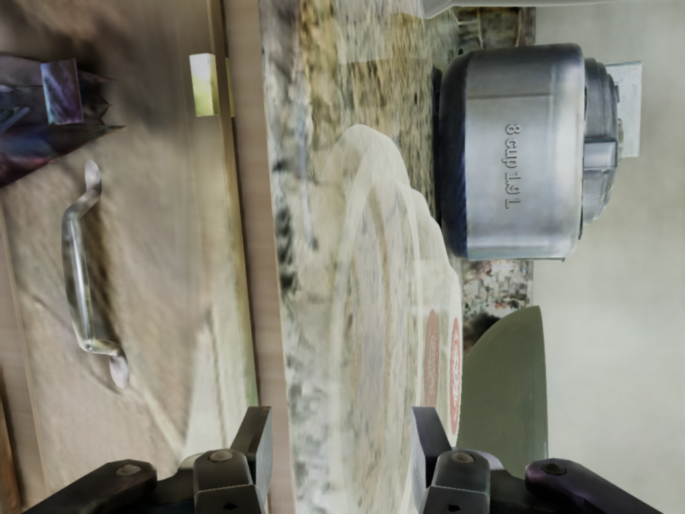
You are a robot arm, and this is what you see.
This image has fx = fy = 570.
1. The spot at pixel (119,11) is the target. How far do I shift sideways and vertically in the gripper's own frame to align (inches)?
Left: 3.8 in and up: 6.1 in.
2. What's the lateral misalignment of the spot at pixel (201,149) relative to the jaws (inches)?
Left: 2.5 in.
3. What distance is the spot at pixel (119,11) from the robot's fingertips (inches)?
Around 7.9 in.
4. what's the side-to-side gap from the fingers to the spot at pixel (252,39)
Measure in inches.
Left: 1.6 in.
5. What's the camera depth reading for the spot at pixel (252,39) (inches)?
Around 10.2 in.
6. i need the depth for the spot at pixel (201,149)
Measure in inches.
Around 10.0 in.
